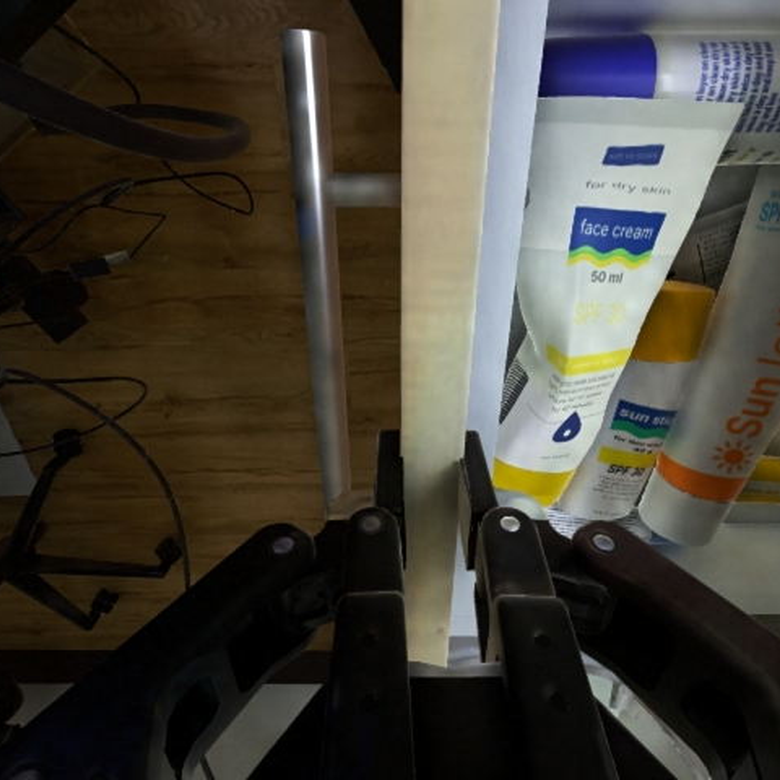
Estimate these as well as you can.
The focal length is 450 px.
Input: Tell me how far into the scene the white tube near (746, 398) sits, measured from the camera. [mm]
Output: 180mm
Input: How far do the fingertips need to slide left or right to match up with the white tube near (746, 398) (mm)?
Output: right by 128mm
